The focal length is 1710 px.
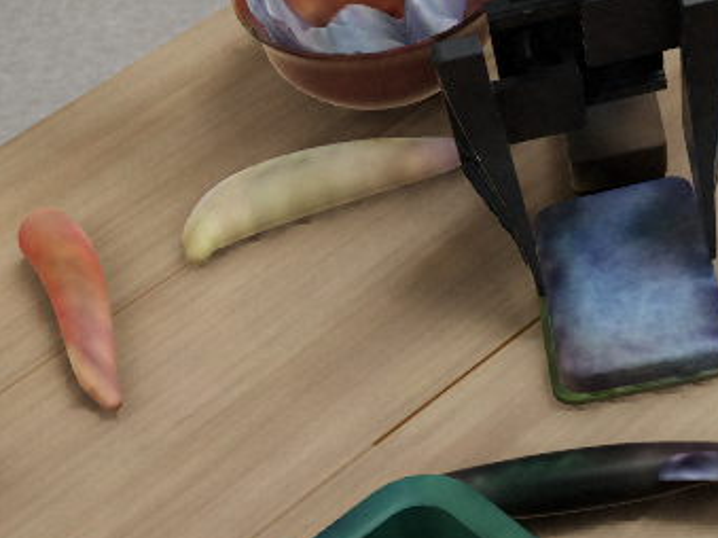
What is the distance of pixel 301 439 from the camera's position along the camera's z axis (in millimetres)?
746

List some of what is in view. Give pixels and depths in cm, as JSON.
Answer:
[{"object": "blue grey sponge", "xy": [594, 253], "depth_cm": 77.4}, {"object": "orange carrot", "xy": [68, 276], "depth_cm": 80.8}]

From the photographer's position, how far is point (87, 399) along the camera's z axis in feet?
2.577

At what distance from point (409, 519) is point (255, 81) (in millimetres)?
367

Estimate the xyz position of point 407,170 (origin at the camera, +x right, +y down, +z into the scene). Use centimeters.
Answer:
(2.4, -4.9, 85.0)

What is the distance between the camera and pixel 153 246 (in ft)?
2.806

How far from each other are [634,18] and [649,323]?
13.0cm

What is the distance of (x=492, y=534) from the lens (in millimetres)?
619

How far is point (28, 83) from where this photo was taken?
1.767 metres

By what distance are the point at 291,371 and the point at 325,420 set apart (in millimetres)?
36

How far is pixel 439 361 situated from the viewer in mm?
767

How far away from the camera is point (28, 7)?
73.63 inches

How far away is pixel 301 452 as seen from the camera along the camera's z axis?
74.1cm

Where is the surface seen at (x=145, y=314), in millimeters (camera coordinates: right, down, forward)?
(-102, 22, 820)

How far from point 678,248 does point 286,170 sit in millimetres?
198
